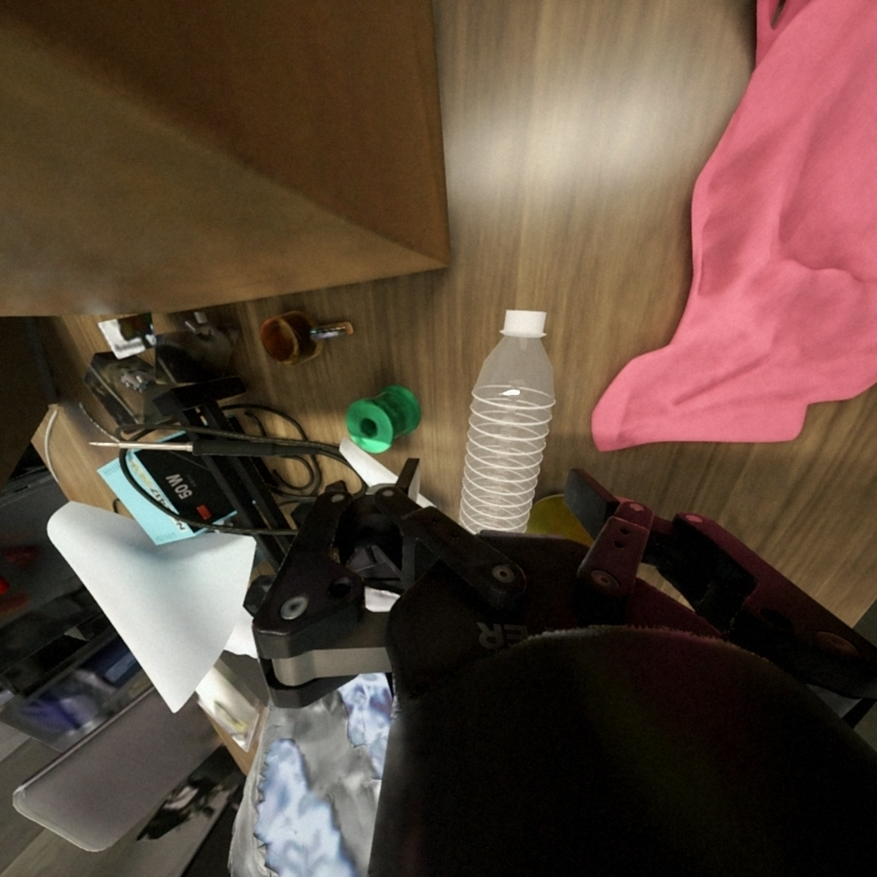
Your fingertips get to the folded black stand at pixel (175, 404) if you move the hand 288 mm left, 15 mm up and 103 mm forward.
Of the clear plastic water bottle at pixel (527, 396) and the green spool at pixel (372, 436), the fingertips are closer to the clear plastic water bottle.
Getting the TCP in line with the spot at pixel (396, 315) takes 70 mm left and 94 mm up.
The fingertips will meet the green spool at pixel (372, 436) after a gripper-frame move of 95 mm left, 10 mm down and 86 mm forward.
